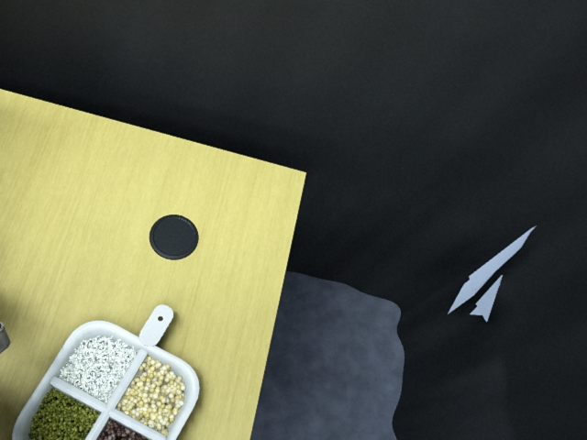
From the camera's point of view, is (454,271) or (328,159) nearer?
(328,159)

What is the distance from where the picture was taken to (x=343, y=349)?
160.9 cm

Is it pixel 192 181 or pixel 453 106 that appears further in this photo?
pixel 453 106

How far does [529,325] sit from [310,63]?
53.0cm

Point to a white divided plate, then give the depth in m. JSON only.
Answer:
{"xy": [23, 423], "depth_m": 0.703}

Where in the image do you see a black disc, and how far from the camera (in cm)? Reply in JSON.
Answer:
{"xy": [179, 242], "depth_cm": 83.6}

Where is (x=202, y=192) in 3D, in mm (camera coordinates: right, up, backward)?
(-119, 35, -871)

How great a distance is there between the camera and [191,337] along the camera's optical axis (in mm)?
796

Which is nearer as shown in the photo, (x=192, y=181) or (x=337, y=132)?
(x=192, y=181)

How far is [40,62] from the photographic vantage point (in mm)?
938

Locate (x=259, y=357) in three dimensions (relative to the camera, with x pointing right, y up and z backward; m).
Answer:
(-0.041, -0.165, -0.803)

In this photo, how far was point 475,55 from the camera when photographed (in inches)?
32.79

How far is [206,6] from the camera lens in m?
0.813

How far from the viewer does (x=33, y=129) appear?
0.858m

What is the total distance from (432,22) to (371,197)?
469 mm

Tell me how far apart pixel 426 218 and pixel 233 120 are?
17.05 inches

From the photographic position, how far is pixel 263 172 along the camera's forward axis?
901mm

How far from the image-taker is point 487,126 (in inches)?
37.58

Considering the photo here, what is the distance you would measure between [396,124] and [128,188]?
0.404 meters
